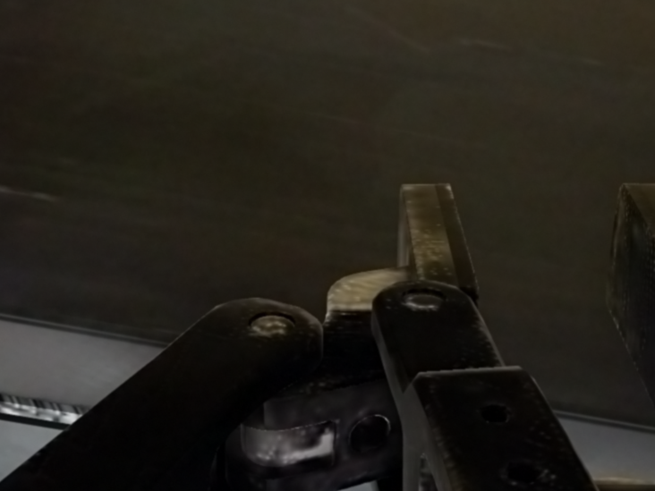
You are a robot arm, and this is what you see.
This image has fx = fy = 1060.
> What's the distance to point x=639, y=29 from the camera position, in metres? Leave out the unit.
0.326
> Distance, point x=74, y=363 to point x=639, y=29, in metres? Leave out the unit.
0.210
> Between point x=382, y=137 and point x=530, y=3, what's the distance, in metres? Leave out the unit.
0.095
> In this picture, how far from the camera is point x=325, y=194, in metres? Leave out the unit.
0.239
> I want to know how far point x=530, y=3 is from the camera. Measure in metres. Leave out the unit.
0.324
